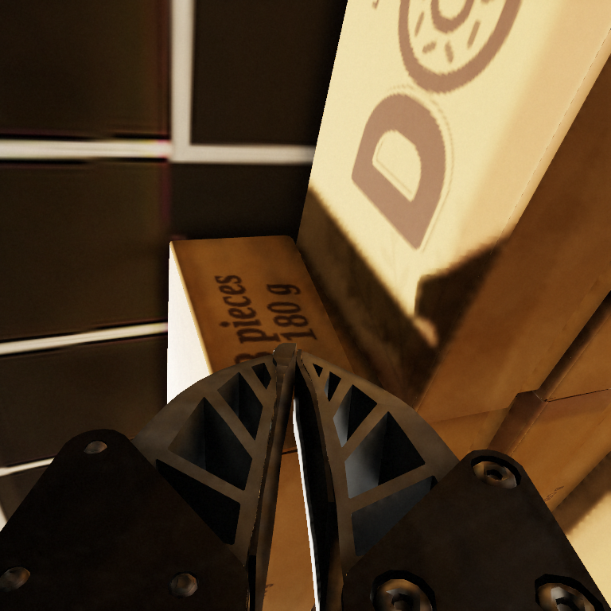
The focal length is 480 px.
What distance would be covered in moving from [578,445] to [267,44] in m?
0.196

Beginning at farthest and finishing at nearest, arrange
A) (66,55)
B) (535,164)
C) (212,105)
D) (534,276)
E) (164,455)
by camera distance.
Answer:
(212,105), (66,55), (534,276), (535,164), (164,455)

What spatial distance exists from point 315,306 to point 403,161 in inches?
2.33

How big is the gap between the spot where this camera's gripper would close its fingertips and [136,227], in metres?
0.095

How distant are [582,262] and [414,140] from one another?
0.049m

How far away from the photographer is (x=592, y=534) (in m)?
0.250

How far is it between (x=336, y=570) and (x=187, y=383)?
4.69 inches

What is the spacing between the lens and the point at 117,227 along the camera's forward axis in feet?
0.578

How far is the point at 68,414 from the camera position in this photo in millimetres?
228

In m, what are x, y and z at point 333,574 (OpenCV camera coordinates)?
(0.004, 0.034, 0.062)

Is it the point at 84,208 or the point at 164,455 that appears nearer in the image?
the point at 164,455

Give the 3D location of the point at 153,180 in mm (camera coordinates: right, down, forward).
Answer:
(-53, -44, 170)

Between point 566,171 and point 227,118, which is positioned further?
point 227,118

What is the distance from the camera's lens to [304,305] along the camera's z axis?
16.5cm

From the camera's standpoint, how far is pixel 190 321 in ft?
0.511

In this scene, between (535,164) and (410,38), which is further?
(410,38)

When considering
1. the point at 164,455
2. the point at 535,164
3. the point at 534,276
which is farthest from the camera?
the point at 534,276

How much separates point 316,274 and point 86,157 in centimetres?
8.7

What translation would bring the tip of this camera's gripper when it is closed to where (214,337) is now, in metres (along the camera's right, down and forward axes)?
(-0.024, -0.011, 0.022)

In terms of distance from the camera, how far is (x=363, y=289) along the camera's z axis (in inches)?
5.94

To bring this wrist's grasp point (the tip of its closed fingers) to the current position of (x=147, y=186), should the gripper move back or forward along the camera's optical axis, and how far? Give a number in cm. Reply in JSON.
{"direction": "forward", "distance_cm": 4.6}

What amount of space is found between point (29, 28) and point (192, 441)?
0.122 metres

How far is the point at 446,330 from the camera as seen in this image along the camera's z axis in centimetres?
11.6

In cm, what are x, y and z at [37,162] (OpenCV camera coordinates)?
(-8.4, -4.5, 15.2)

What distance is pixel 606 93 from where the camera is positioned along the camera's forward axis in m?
0.081

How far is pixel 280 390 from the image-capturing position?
8.8 centimetres

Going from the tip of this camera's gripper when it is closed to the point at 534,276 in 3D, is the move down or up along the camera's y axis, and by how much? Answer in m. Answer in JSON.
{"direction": "up", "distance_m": 0.027}
